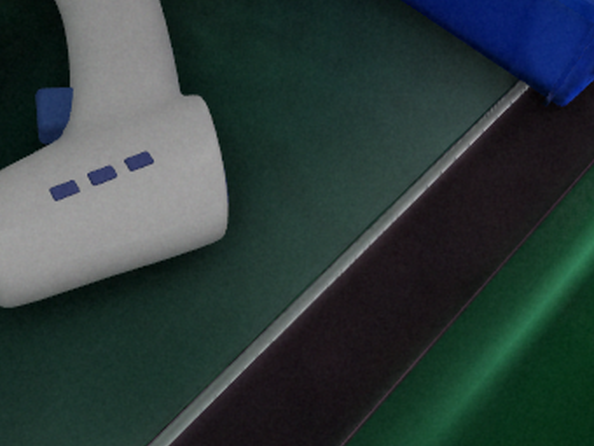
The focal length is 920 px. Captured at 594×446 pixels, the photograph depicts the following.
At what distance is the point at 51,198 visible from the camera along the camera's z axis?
268 mm

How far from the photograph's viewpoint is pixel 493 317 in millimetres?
354

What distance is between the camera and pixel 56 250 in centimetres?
26.4

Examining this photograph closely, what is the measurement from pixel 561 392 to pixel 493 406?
0.03 m

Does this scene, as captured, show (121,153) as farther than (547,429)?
No

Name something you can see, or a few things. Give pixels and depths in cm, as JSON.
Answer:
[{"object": "thermometer", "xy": [70, 228], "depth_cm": 26.6}]

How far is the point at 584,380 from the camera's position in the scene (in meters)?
0.35

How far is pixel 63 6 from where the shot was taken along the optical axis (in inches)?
12.93

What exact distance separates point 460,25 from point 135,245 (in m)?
0.17

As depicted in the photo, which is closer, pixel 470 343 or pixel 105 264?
pixel 105 264

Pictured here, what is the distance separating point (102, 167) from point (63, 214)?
0.066 feet

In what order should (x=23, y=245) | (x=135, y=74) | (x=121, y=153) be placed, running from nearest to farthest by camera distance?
1. (x=23, y=245)
2. (x=121, y=153)
3. (x=135, y=74)

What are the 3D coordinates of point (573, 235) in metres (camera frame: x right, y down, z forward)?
(0.110, 0.005, 0.381)

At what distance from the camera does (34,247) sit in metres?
0.26

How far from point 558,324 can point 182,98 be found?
0.17 m

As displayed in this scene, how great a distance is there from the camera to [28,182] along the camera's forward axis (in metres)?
0.27

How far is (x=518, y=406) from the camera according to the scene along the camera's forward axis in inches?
13.25

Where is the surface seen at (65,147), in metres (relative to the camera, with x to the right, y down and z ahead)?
(-0.072, -0.024, 0.282)
